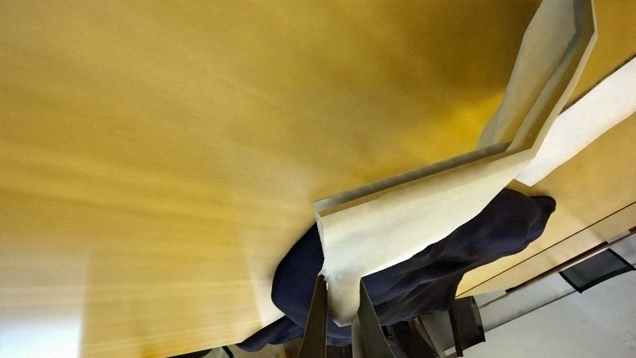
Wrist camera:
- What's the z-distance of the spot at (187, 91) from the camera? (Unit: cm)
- 13.5 centimetres.
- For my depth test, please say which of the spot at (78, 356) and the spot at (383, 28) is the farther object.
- The spot at (78, 356).
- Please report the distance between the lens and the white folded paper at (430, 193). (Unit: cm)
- 6.5 centimetres.
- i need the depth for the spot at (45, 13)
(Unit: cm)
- 9.8 centimetres.
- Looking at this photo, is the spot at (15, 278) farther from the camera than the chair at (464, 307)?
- No.
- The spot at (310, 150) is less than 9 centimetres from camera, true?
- No.
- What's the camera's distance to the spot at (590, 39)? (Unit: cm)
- 8.7 centimetres.
